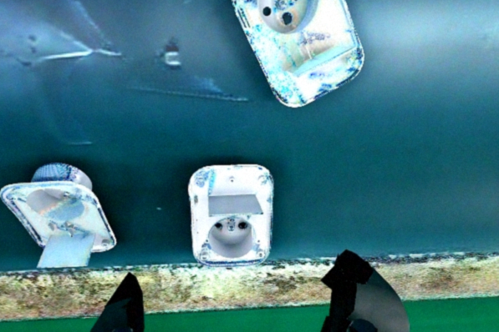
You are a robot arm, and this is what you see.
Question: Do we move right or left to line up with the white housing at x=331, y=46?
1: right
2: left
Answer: 1

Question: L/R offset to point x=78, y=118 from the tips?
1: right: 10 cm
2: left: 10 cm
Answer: 2

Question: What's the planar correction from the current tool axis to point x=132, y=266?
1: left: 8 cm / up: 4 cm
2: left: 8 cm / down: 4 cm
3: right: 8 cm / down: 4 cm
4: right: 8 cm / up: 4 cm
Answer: 2

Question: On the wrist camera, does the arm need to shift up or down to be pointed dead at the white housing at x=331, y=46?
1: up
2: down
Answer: 1

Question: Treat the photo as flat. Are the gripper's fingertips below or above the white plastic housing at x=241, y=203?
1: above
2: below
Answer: 2

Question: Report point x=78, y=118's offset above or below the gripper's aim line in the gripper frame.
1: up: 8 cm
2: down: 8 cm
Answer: 1

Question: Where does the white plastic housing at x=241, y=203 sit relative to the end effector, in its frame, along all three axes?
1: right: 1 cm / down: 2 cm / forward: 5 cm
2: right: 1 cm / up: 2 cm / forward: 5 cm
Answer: 2

